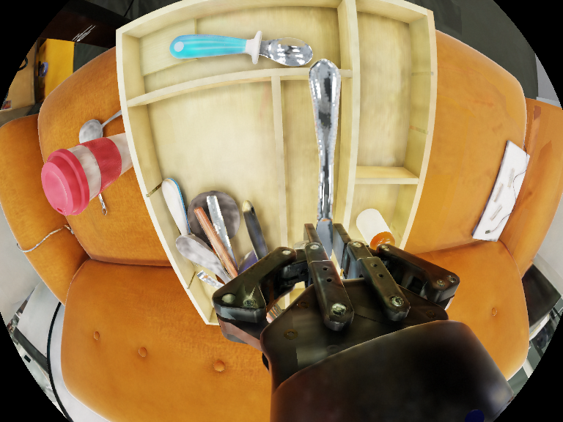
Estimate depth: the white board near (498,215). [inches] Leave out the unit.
14.5
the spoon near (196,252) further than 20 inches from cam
No
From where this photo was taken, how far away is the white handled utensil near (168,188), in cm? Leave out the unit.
20.5
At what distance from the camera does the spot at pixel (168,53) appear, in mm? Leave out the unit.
139
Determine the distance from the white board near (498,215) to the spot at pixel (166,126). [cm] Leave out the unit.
79.6
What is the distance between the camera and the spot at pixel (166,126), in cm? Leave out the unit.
18.4
